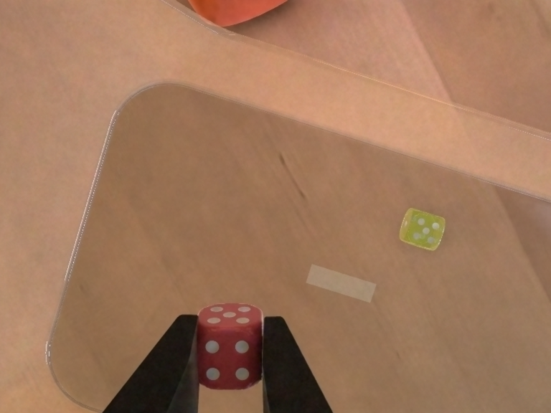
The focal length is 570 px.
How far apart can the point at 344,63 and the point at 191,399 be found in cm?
16.8

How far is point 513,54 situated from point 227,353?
0.188m

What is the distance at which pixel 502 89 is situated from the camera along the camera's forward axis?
0.240 m

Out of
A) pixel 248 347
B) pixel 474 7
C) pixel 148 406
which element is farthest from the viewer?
pixel 474 7

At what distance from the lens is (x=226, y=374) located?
116 mm

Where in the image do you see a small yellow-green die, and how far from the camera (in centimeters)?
(431, 226), 22.7 centimeters

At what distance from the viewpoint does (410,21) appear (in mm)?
238

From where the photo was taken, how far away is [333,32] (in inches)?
9.38

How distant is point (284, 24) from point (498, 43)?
0.293ft

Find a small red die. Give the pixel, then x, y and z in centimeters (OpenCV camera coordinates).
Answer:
(232, 361), at (-0.9, 3.1, 11.6)

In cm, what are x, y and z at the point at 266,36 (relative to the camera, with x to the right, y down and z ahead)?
(-0.4, -7.1, 23.9)

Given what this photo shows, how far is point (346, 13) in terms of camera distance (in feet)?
0.780

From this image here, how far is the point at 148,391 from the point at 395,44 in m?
0.187

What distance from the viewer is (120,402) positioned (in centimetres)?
9.3

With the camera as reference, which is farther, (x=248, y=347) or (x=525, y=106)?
(x=525, y=106)

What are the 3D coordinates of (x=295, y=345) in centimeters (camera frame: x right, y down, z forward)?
(0.4, 2.6, 10.8)

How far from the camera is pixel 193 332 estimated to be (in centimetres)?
11.2

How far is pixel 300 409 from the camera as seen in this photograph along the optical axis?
92 mm

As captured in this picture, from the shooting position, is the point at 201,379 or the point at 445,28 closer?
the point at 201,379
